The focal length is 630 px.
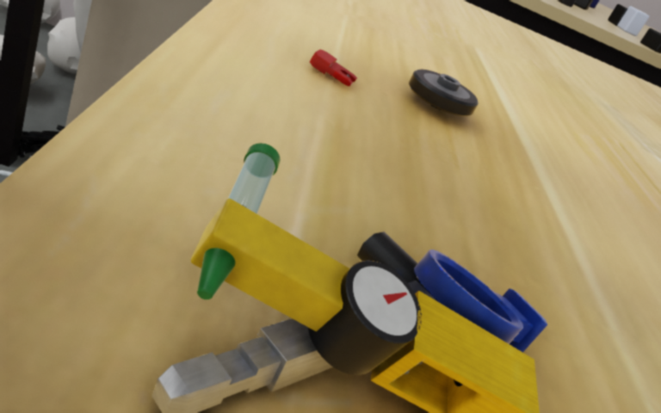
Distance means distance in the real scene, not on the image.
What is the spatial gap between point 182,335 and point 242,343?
0.065 ft

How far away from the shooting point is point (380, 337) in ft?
0.498

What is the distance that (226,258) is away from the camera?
0.148 m

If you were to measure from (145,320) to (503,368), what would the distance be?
3.81 inches

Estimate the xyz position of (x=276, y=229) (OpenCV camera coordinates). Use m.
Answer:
(-0.013, 0.006, 0.158)

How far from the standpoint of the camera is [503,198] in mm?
337

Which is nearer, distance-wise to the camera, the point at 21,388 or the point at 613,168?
the point at 21,388

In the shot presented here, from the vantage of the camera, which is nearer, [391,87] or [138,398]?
[138,398]

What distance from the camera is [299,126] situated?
0.309 metres

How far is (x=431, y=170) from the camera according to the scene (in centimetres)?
32.9

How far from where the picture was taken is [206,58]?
0.335 metres

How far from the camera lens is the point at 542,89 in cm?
61.2

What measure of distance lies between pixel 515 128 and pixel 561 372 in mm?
268

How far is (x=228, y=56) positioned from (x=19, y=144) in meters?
1.251

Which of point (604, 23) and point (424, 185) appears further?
point (604, 23)

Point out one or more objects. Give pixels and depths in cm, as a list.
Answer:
- clip (329,63): 38.3 cm
- wheel (436,95): 39.9 cm

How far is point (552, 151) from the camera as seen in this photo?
446 millimetres

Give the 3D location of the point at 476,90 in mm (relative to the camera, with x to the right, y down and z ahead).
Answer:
(117, -93, 504)
